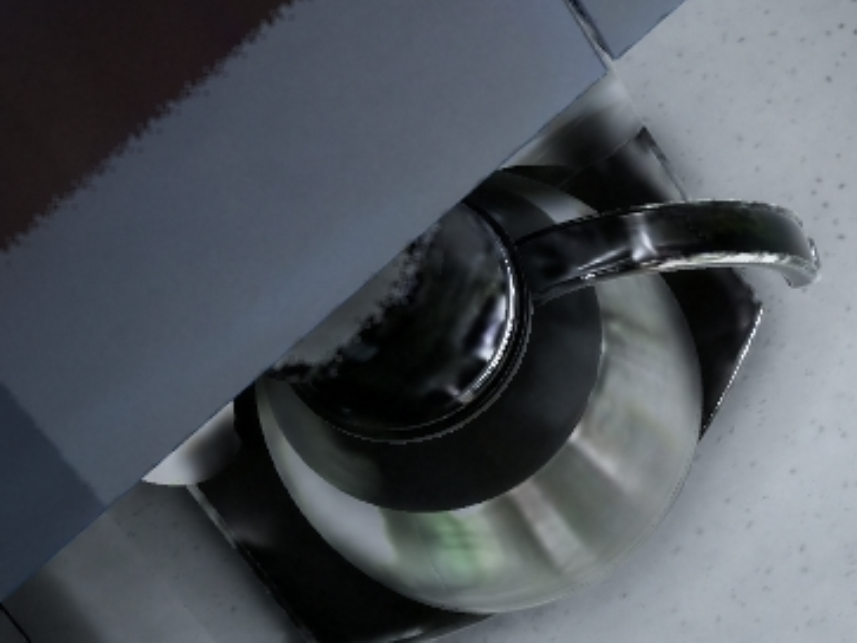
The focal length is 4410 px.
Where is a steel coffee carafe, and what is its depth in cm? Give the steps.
Location: (624, 438)
Endpoints: (344, 556), (748, 201)
Size in pixels = √((748 - 344)² + (556 - 201)²) = 538 px
Real size ≈ 19.1 cm
Depth = focal length · real size / size in pixels = 4410 · 19.1 / 538 = 156.6 cm
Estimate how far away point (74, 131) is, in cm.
83.9
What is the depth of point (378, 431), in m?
1.418
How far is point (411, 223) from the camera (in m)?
1.040
